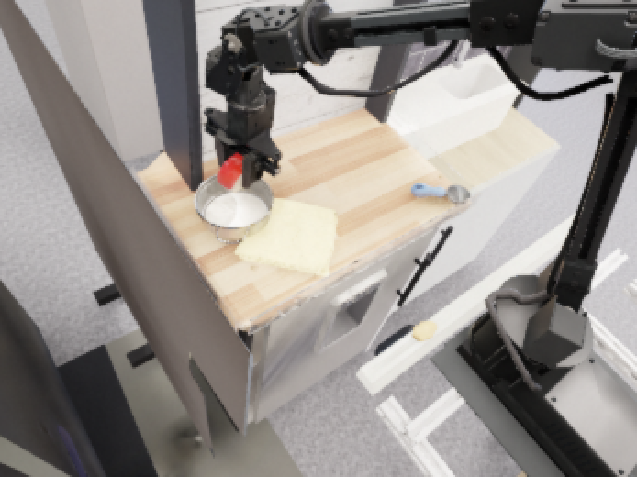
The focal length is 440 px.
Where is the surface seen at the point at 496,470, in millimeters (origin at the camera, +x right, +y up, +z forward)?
(423, -549, 1007)

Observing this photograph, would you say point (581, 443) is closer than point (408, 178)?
Yes

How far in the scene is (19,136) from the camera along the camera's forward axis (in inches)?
55.33

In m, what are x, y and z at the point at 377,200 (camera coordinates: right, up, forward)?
(0.086, 0.054, 0.639)

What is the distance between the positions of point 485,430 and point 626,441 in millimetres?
730

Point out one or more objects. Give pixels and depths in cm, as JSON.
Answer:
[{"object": "yellow folded cloth", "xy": [290, 230], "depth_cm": 57.3}, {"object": "silver metal pot", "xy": [235, 215], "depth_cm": 57.6}, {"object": "blue-handled utensil", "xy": [456, 195], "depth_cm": 66.6}, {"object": "red toy food", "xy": [228, 180], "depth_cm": 49.9}]

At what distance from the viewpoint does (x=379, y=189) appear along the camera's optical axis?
2.142ft

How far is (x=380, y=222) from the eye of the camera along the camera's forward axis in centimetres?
61.4

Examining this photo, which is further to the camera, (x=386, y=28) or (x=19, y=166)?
(x=19, y=166)

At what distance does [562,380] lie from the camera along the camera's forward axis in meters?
0.43

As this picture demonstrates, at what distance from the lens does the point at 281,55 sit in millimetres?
340

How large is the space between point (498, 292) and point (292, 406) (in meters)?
0.73

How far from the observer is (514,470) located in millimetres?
1012

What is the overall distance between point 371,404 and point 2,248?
101.1cm

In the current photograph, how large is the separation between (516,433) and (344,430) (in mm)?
630

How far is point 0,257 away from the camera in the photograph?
3.784 feet

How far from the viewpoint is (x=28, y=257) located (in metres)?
1.16

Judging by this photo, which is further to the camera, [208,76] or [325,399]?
[325,399]
